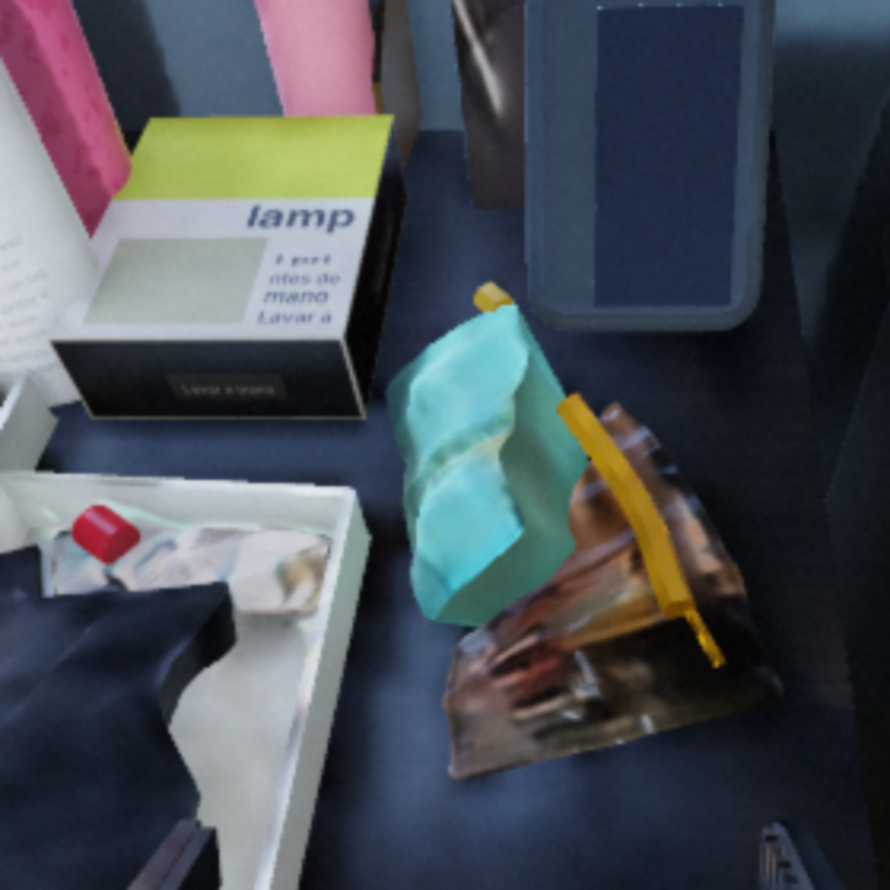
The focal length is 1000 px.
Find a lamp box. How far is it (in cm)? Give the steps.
Location: (287, 316)
Edges: (99, 267), (393, 267)
Span in pixels = 393 - 99 = 294 px
Physical span ≈ 12.0 cm
Depth = focal length * physical span / span in pixels = 1000 * 12.0 / 294 = 40.8 cm
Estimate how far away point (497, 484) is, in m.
0.310
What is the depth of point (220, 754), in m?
0.322
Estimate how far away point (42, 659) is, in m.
0.293
